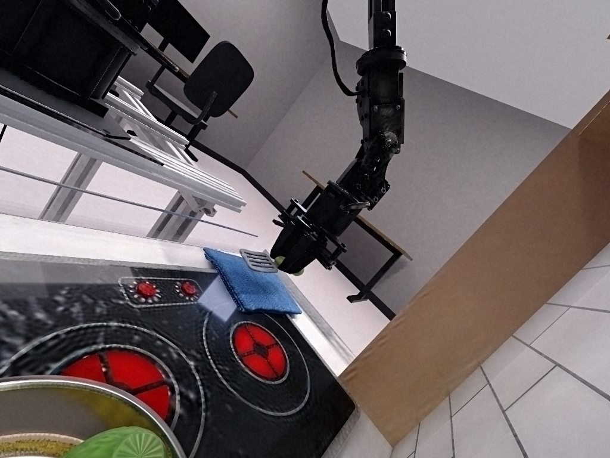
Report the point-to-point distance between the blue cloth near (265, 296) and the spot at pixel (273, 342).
~0.057 m

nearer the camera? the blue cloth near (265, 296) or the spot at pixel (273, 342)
the spot at pixel (273, 342)

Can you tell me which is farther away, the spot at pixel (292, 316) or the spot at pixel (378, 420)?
the spot at pixel (292, 316)

